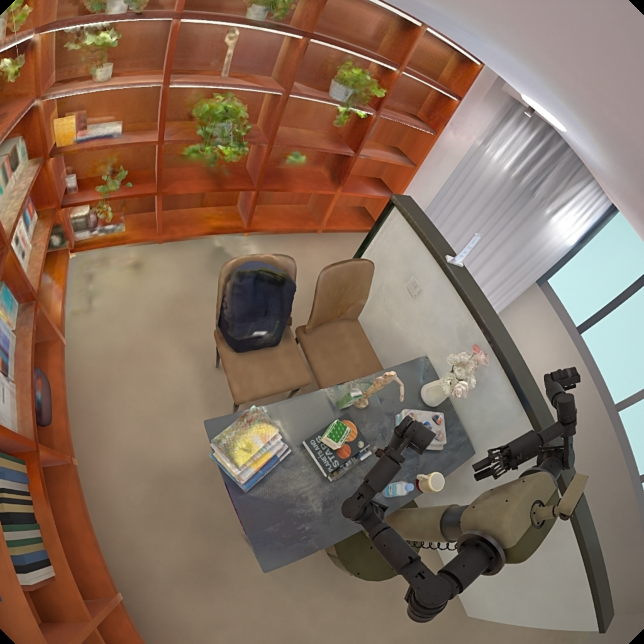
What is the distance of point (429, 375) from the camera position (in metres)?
1.530

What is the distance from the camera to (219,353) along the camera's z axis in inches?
60.91

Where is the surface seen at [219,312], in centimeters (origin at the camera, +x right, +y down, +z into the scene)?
(-50.1, -4.4, 143.6)

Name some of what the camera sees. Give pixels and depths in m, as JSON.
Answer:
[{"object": "dark blue backpack", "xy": [251, 322], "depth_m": 1.420}, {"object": "chair", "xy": [339, 344], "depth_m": 1.816}, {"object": "dark book", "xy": [336, 458], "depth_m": 1.094}, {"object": "yellow book", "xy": [248, 437], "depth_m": 0.966}]

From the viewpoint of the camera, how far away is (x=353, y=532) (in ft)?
3.230

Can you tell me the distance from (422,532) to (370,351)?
3.666 ft

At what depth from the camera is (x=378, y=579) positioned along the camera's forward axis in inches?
47.06

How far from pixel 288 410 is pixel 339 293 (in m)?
0.788

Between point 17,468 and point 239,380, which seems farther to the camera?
point 239,380

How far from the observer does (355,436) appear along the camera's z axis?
3.816ft

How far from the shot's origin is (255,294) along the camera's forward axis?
4.529 feet

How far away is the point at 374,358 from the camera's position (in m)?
1.847

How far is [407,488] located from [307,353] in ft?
3.089

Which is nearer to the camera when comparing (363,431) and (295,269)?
(363,431)

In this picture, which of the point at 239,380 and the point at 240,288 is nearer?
the point at 240,288

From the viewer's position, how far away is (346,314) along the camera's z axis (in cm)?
189.9

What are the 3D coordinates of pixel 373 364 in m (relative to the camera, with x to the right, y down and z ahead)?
(0.313, 0.256, 1.823)

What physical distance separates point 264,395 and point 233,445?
22.53 inches
